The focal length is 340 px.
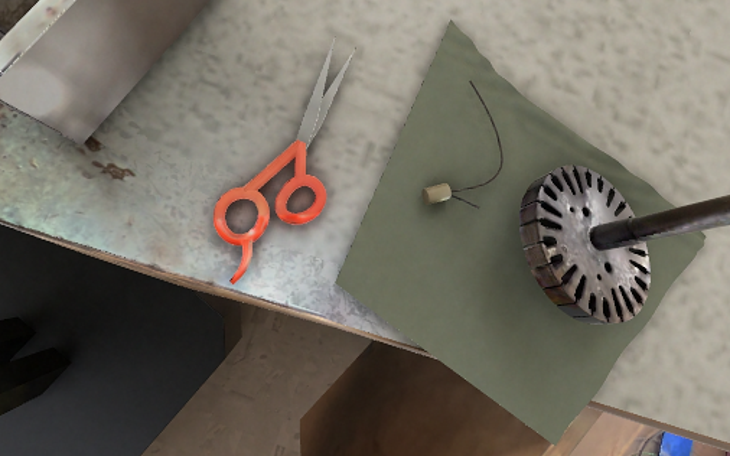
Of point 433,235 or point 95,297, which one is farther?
point 95,297

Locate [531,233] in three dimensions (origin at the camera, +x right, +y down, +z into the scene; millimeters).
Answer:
(101, 4, 220)

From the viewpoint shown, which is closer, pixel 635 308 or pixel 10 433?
pixel 635 308

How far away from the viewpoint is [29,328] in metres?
0.61

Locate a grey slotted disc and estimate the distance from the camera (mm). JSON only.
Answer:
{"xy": [586, 240], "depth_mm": 234}

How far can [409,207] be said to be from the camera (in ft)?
0.81

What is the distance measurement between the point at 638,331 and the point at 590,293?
8.4 cm

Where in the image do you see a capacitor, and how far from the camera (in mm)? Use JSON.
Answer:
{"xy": [436, 194], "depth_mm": 239}

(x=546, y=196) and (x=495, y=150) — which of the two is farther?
(x=495, y=150)

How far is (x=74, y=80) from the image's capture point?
17.7 centimetres

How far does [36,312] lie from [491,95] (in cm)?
88.4

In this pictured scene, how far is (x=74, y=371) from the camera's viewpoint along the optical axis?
2.037 ft

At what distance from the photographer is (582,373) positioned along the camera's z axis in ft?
0.85

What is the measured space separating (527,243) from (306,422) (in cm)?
68.0

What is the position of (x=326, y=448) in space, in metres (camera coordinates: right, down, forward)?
(-0.068, 0.376, 0.562)

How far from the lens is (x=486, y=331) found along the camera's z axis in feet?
0.81

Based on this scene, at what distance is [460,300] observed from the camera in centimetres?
24.6

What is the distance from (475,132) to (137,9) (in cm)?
23.4

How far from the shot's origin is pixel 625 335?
10.62 inches

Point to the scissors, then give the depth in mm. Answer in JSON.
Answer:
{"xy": [300, 145], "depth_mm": 232}
